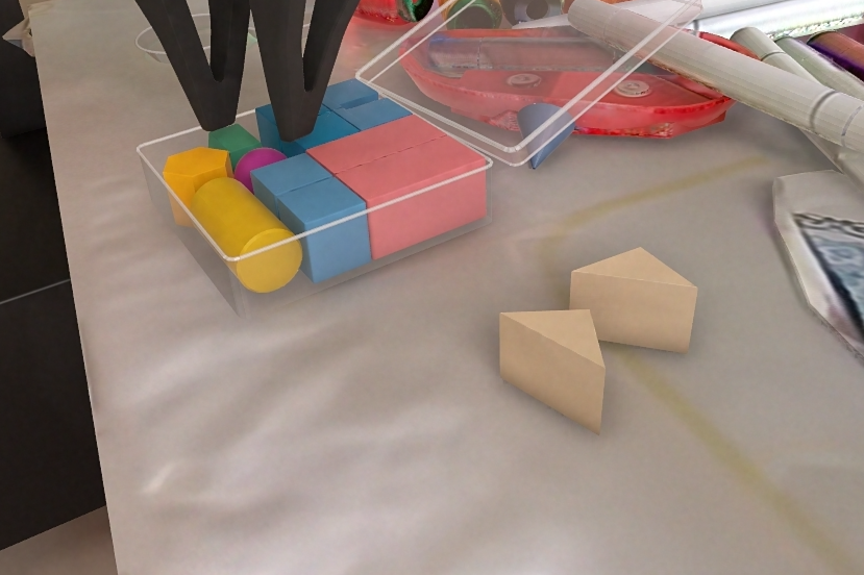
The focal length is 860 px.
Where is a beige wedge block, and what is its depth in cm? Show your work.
Position in the image: (653, 299)
Edge pixels: (570, 285), (695, 305)
Size in pixels = √((695 − 570)² + (305 − 285)²) = 127 px
Real size ≈ 2.8 cm
Depth = focal length × real size / size in pixels = 860 × 2.8 / 127 = 19.0 cm
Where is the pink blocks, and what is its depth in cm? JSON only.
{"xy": [411, 138], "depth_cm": 26.6}
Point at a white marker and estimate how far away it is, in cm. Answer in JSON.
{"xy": [771, 82], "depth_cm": 26.6}
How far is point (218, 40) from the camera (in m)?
0.272
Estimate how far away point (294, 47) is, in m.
0.239
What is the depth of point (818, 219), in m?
0.244
